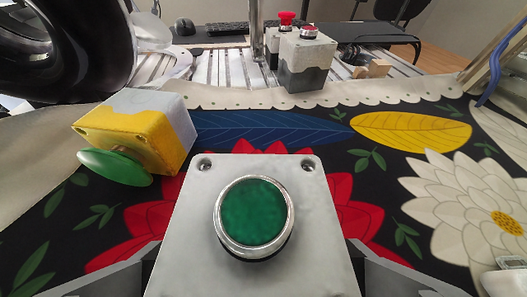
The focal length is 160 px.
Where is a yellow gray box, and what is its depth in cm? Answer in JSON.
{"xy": [132, 124], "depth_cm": 13.8}
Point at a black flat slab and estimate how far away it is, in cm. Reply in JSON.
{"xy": [344, 31], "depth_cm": 50.5}
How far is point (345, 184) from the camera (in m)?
0.184
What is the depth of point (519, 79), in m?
0.258
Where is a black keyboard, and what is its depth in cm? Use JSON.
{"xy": [220, 30], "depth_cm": 49.2}
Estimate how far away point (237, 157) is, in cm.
8.6
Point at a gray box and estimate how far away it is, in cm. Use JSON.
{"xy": [305, 68], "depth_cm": 27.0}
